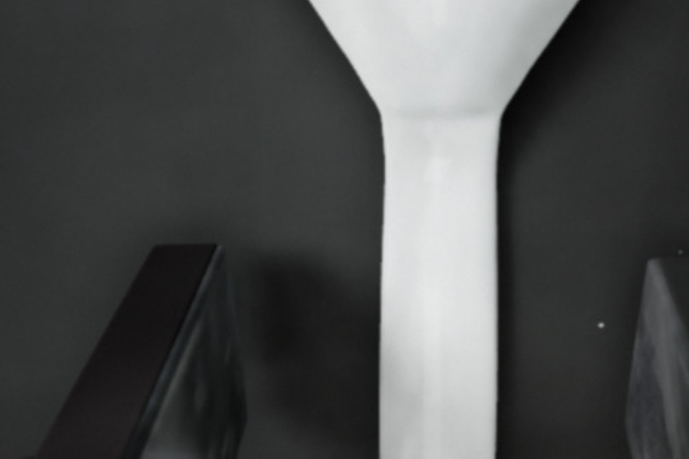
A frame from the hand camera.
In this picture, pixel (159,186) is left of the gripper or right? Left
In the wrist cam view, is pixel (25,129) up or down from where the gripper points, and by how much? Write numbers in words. Up two centimetres
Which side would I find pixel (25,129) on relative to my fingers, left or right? Left
